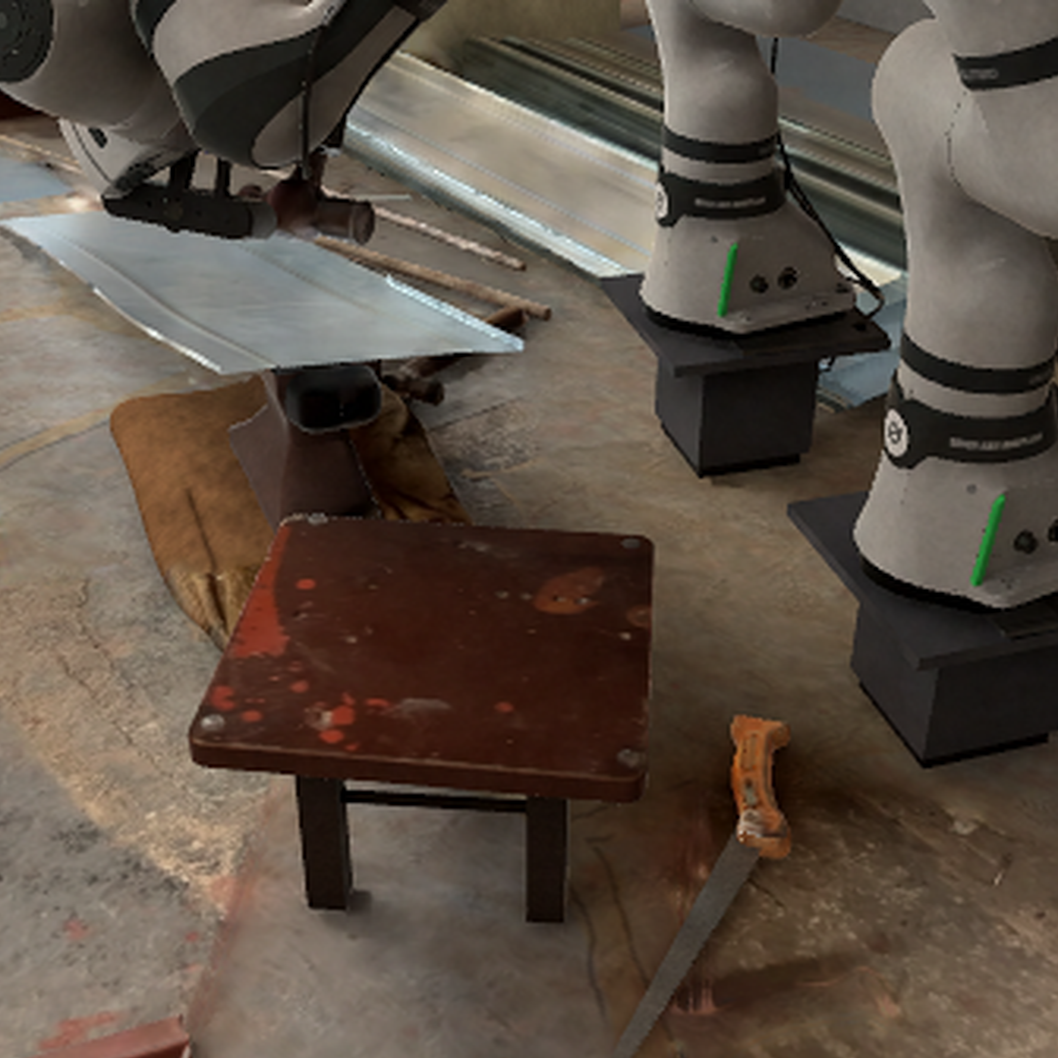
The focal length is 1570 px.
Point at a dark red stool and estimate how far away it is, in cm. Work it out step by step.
Pixel: (369, 621)
Endpoints: (198, 704), (648, 732)
Size in the image = sqrt((648 - 198)^2 + (732 - 704)^2) = 451 px
True size ≈ 29.3 cm
Depth = focal length * true size / size in the image = 1570 * 29.3 / 451 = 102.0 cm
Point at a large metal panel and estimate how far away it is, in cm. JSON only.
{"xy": [291, 325], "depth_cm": 132.6}
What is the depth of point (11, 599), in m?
1.457
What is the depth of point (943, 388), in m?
1.118
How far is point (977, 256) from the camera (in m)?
1.094
